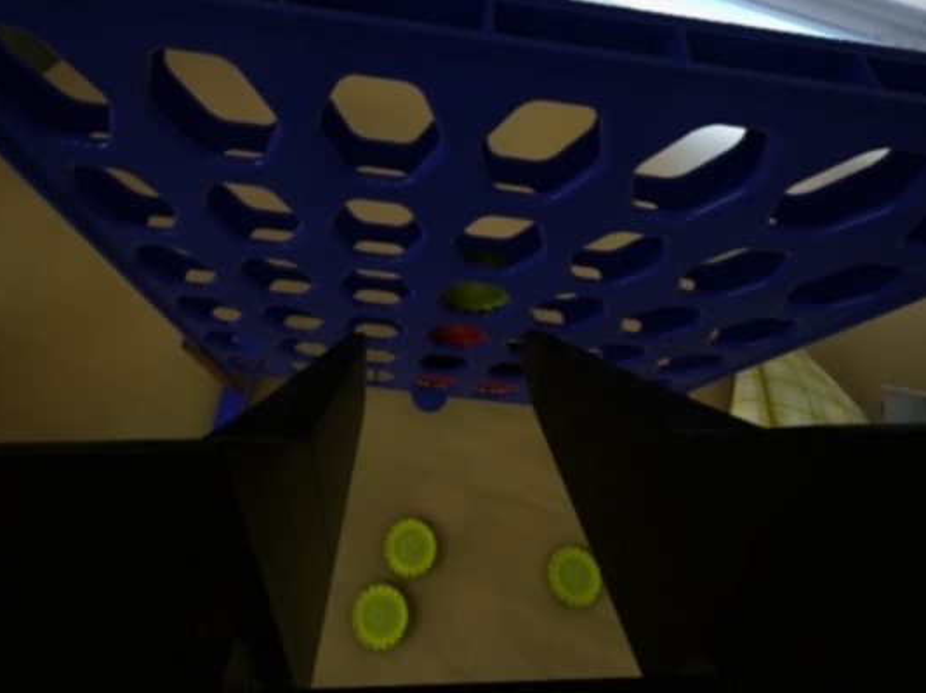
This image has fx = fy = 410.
Q: How far are the gripper fingertips from the yellow disc seen at column 374, row 607?
A) 20.0 cm
B) 11.6 cm
A: A) 20.0 cm
Q: In the wrist camera image, what side-to-side and up-down translation aligns the tool tip with point column 75, row 216?
A) 10.5 cm to the left and 3.1 cm up
B) 10.5 cm to the right and 3.1 cm down
C) 10.5 cm to the left and 3.1 cm down
D) 10.5 cm to the right and 3.1 cm up
A: A) 10.5 cm to the left and 3.1 cm up
Q: Looking at the image, how far left or right of the fingertips is point column 42, row 435?
A) 24.4 cm to the left
B) 24.4 cm to the right
A: A) 24.4 cm to the left
Q: What forward distance along the approach axis separates the fingertips from point column 42, row 435?
A) 11.0 cm
B) 5.2 cm
C) 23.1 cm
A: A) 11.0 cm
